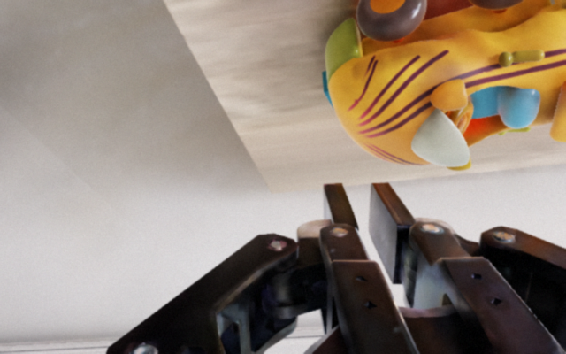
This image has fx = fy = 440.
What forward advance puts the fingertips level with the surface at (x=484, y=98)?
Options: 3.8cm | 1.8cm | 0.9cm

3.8cm

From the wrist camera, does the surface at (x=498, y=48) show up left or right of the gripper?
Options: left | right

right

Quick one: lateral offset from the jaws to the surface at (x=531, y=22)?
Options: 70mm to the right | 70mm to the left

70mm to the right

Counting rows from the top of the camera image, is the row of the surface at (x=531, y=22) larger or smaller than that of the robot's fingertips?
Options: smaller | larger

smaller

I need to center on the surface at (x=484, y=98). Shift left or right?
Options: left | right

right

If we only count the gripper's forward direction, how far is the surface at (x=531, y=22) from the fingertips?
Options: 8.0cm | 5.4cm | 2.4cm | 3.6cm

2.4cm

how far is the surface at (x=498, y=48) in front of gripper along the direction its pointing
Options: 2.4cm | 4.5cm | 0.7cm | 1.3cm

2.4cm

